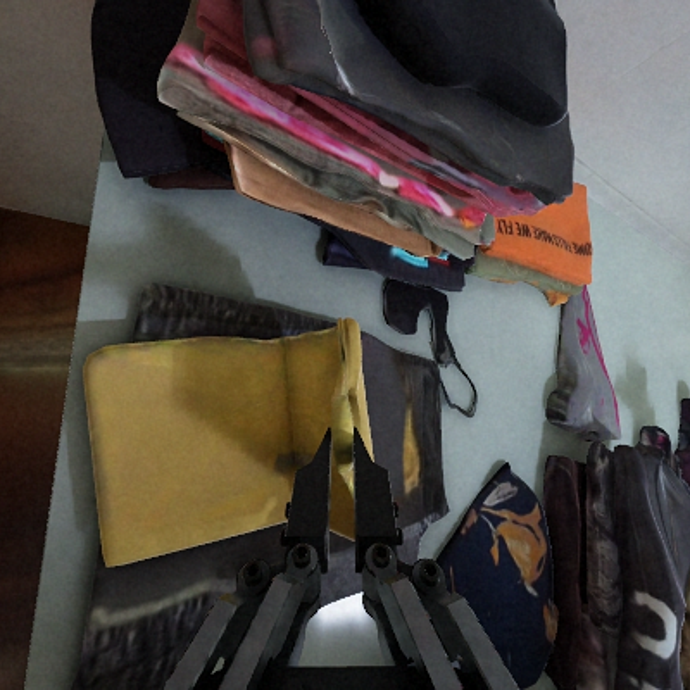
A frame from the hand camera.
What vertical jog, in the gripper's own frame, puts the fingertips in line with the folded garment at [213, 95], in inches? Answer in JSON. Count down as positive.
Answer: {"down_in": -5.9}
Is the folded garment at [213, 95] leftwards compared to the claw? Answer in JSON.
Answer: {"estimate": true}
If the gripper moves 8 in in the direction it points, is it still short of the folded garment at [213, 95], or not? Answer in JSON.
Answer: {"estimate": false}
